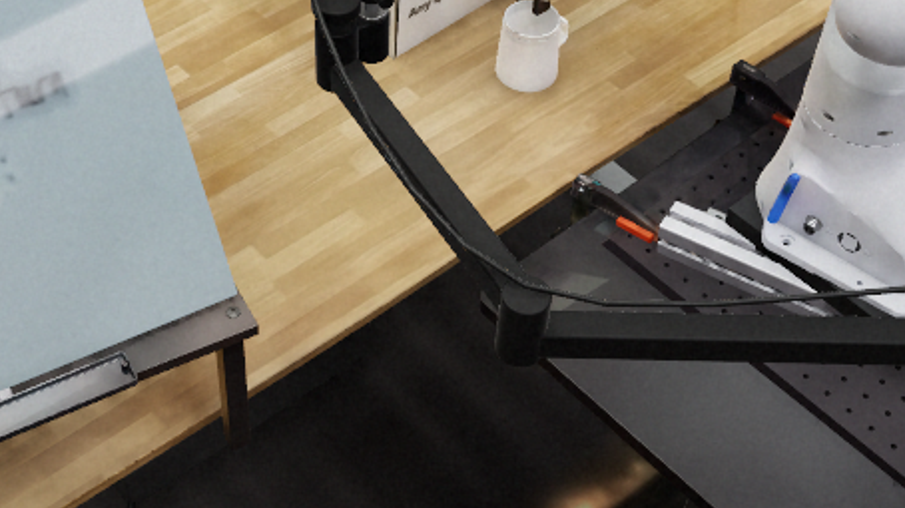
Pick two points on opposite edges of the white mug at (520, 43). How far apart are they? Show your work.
Actual size ≈ 6.8 cm
Endpoints: (500, 38), (557, 54)
Size in the image = √((557 - 500)² + (54 - 38)²) = 59 px
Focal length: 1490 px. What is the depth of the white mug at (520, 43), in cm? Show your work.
Depth = focal length × actual size / size in the image = 1490 × 6.8 / 59 = 171.7 cm
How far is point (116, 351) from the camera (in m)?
1.25
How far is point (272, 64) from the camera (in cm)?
176.7
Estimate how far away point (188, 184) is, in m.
1.26
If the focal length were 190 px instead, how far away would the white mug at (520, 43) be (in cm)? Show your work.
Depth = focal length × actual size / size in the image = 190 × 6.8 / 59 = 21.9 cm
